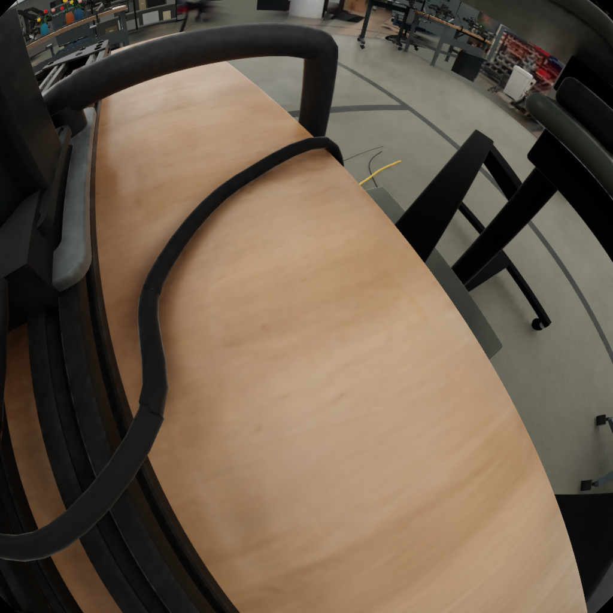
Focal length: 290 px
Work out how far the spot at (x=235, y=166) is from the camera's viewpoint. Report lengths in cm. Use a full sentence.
The distance from the camera to the spot at (x=235, y=166) is 11.5 cm.
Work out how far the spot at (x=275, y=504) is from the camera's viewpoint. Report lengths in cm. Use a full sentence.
The distance from the camera to the spot at (x=275, y=504) is 6.3 cm.
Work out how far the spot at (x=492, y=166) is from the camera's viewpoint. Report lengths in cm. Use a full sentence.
The distance from the camera to the spot at (x=492, y=166) is 54.0 cm.
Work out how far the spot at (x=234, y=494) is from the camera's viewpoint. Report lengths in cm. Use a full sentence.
The distance from the camera to the spot at (x=234, y=494) is 6.3 cm.
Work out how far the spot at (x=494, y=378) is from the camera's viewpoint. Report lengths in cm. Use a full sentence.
The distance from the camera to the spot at (x=494, y=378) is 8.6 cm.
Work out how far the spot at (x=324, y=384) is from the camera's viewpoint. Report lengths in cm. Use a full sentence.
The distance from the camera to the spot at (x=324, y=384) is 7.9 cm.
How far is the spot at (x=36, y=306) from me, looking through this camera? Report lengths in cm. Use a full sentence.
In camera coordinates, the spot at (x=36, y=306) has a depth of 5.5 cm.
